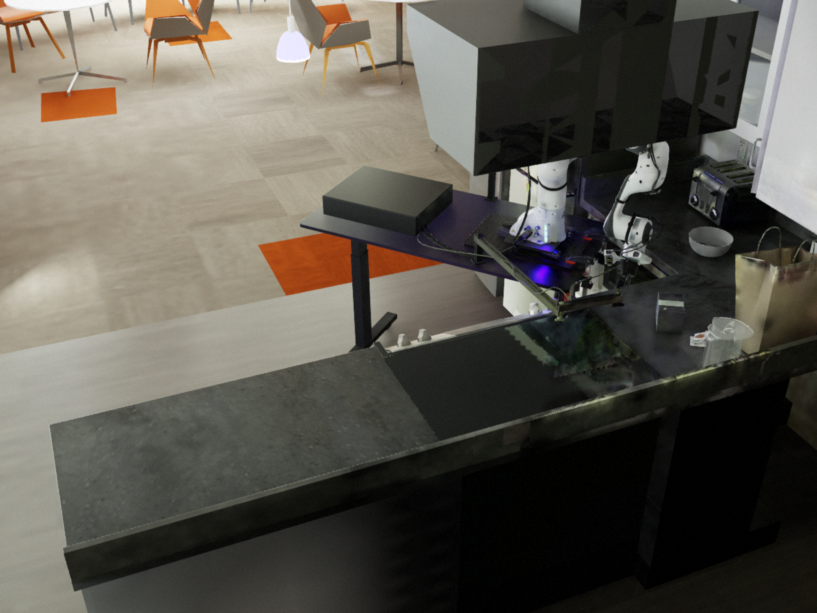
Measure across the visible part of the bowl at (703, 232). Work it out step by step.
Real size ~ 17.1 cm
Edge pixels: (689, 242), (732, 242)
Size in pixels = 732 - 689 = 43 px
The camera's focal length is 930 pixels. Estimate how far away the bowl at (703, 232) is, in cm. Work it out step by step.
Depth = focal length * real size / size in pixels = 930 * 17.1 / 43 = 369.8 cm
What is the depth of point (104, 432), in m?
2.786
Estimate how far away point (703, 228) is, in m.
3.746
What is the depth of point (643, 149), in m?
3.351
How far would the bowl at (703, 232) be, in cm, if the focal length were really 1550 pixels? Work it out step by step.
Depth = focal length * real size / size in pixels = 1550 * 17.1 / 43 = 616.4 cm
